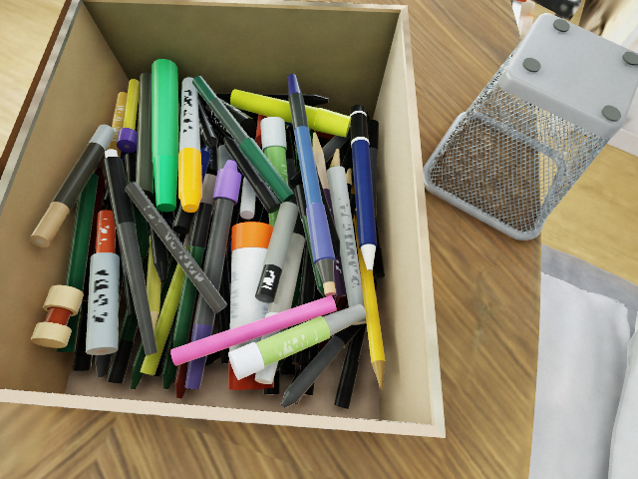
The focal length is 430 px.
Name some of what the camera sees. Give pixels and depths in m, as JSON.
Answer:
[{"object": "highlighter", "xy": [160, 131], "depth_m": 0.263}, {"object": "pen", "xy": [135, 267], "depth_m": 0.232}, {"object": "gray bin", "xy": [596, 84], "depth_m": 0.241}]

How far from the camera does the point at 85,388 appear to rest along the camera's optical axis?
249 millimetres

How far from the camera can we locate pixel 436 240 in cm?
31.5

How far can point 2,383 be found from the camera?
194mm

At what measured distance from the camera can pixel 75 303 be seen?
222 millimetres

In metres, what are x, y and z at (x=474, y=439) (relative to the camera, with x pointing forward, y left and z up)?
(0.259, -0.094, -0.121)

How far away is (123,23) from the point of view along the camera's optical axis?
0.859 ft

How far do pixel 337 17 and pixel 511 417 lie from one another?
27.0 centimetres

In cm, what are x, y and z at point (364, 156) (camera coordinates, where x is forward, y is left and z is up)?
(27.8, -3.0, 5.4)

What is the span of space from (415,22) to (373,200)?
0.247 m

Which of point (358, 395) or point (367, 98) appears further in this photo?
point (367, 98)

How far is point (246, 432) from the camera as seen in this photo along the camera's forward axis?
25.0 cm

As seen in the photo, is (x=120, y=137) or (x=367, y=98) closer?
(x=120, y=137)

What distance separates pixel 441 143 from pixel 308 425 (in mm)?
260

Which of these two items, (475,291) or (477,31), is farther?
(477,31)

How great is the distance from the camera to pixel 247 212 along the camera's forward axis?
0.268 meters

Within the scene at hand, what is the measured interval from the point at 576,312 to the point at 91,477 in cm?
74.5

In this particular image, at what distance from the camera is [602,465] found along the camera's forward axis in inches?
24.19
